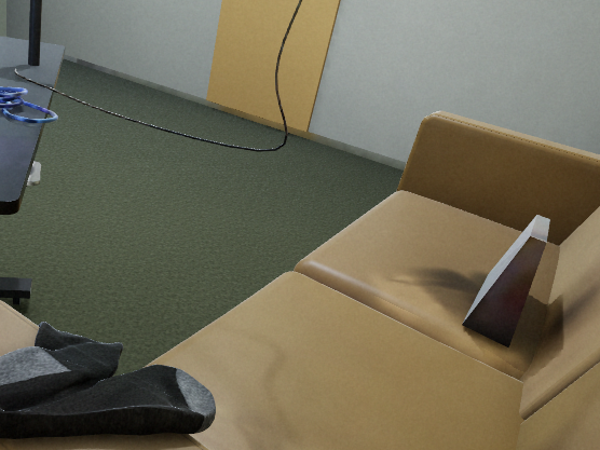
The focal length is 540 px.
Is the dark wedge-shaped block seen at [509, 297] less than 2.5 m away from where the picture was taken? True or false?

True

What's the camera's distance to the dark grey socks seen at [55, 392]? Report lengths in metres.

About 0.33 m

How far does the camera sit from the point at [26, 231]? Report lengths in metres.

About 1.86 m

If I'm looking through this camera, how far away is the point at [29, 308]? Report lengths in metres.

About 1.48 m

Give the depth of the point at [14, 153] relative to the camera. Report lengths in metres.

About 0.62 m

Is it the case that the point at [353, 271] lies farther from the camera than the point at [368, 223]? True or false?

False

